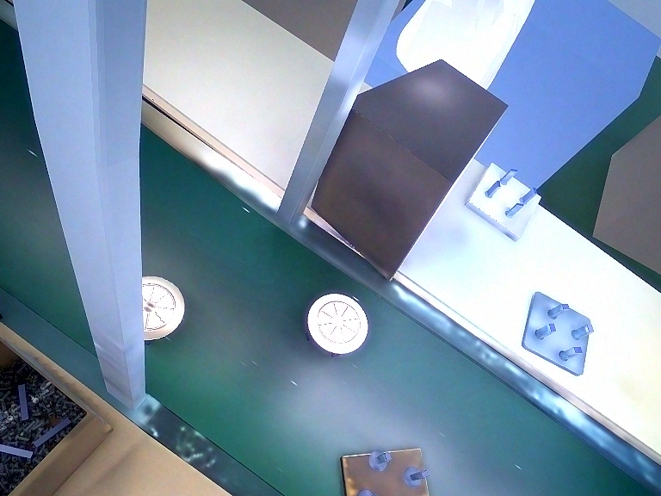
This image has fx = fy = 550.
The range from the camera to the upright carton seen at 400,160 is 0.858 m.
The blue-grey jig seen at 557,340 has a width of 0.139 m.
